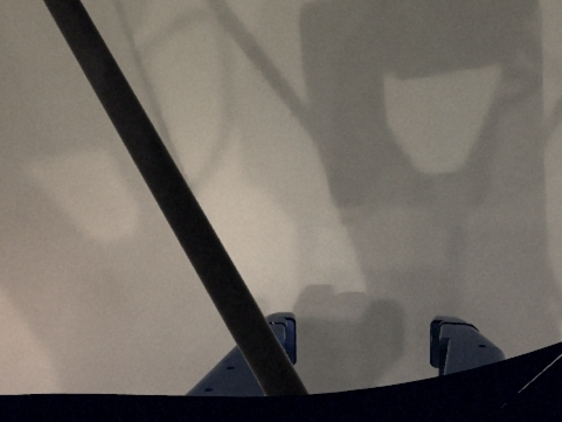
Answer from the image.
| the point at (375, 276) vs the point at (215, 389) nearer camera | point at (215, 389) |
| camera range to the point at (348, 98) (m) | 0.23 |
| range the point at (172, 15) to the point at (348, 98) (m) | 0.05 |
| the point at (172, 15) distance from lens (m) | 0.23 |
| the point at (366, 120) z distance from camera (m) | 0.23 |
| direct distance the point at (375, 276)–the point at (215, 389) (m) | 0.10 |
